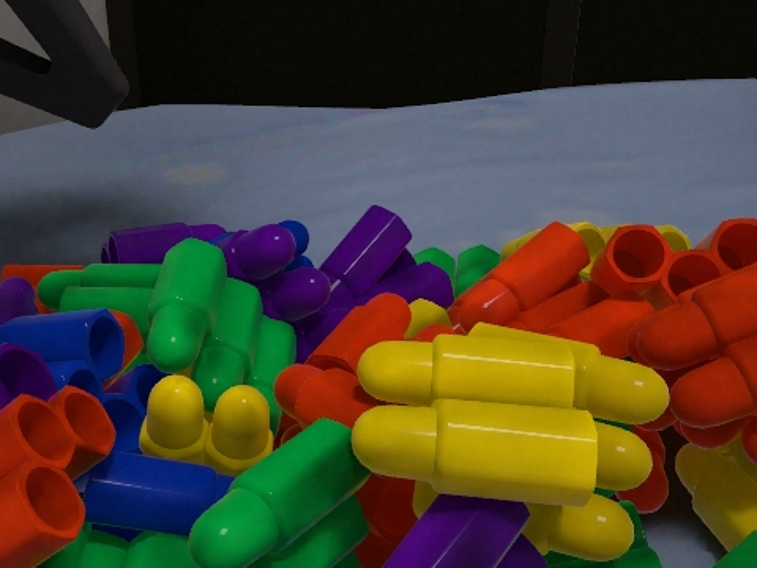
Please work out how wide the yellow block at pixel column 510, row 450 is. Give it in inches. 1.4 in
